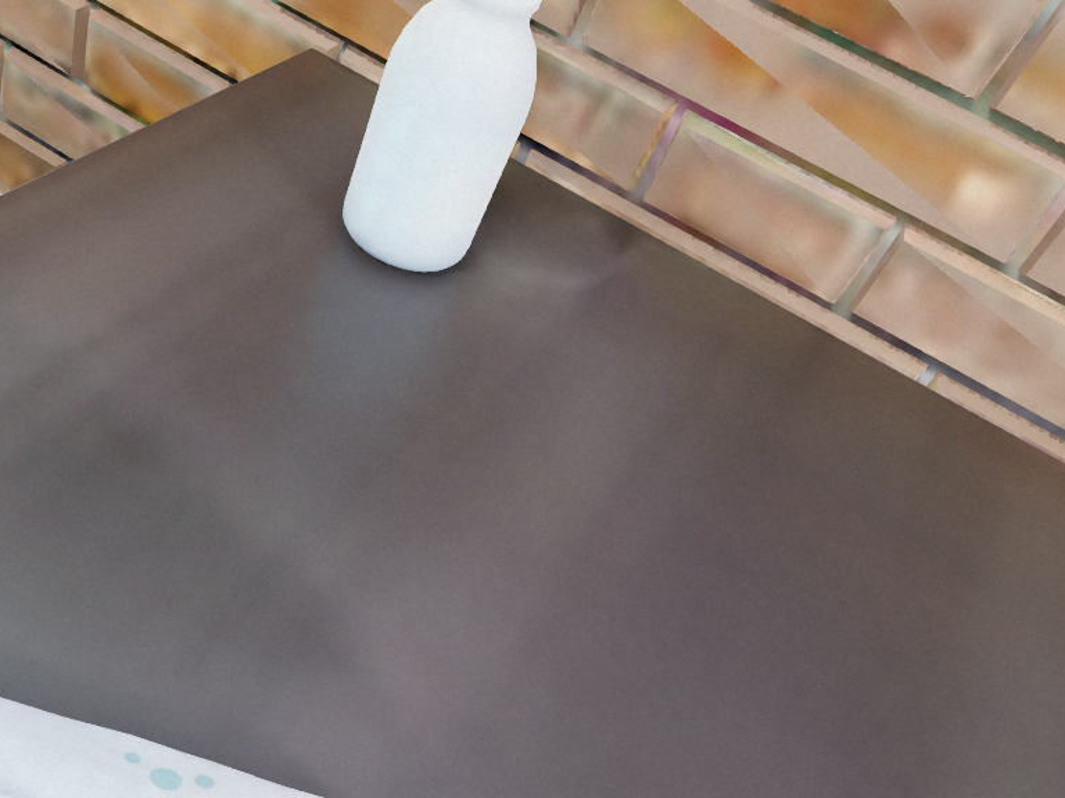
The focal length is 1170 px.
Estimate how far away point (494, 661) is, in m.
0.38
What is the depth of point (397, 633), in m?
0.38
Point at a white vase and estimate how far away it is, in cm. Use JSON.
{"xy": [422, 196], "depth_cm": 50.4}
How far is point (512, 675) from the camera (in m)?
0.38
